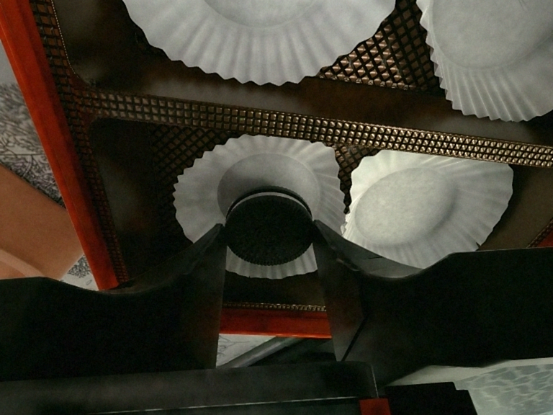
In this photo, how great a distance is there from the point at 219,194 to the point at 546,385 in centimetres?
49.2

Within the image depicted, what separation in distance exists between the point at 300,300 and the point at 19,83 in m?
0.144

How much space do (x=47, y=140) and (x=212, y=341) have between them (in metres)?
0.089

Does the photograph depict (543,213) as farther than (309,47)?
Yes

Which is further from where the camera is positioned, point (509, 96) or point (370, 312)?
point (509, 96)

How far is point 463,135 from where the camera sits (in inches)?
3.86

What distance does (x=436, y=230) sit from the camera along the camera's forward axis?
18.5 centimetres

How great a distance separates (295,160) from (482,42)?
9.5cm

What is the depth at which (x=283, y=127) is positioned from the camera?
3.68 inches

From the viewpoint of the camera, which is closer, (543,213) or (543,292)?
(543,292)

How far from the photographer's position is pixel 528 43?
0.400 feet

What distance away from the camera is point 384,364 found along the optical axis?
6.5 cm

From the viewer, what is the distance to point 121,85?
0.290 ft

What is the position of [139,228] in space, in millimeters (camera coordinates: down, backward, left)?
(10, -142, 69)

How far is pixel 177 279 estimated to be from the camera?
81mm

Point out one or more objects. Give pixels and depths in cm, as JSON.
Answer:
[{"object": "orange rimmed cookie box", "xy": [14, 17], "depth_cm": 6.7}]

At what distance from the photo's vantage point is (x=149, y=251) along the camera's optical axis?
0.161 m

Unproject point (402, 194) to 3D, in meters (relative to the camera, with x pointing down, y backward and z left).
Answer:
(-0.008, -0.168, -0.075)
